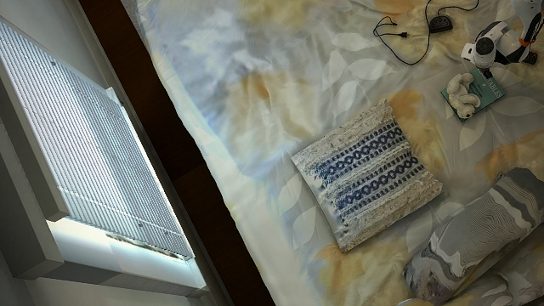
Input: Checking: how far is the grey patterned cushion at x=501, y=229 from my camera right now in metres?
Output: Approx. 3.84 meters
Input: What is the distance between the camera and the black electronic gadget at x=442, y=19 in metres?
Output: Approx. 4.23 meters
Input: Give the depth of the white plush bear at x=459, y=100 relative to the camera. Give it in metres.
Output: Approx. 4.08 meters
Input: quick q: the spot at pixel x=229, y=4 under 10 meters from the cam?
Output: Yes
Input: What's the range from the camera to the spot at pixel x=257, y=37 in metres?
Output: Approx. 4.44 meters
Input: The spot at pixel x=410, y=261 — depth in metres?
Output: Approx. 4.08 meters
